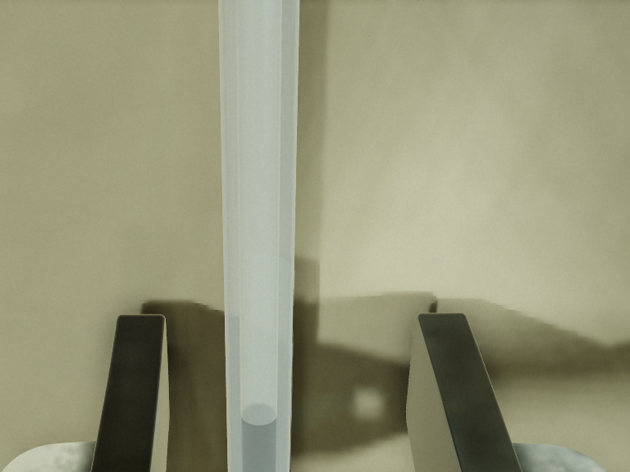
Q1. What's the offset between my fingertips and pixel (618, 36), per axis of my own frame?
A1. 43 mm to the right, 51 mm up, 5 mm forward

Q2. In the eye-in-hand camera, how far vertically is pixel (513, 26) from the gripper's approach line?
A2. 52 mm up

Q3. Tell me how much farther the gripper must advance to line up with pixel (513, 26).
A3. Approximately 5 mm

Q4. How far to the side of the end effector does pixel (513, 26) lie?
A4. 29 mm to the right

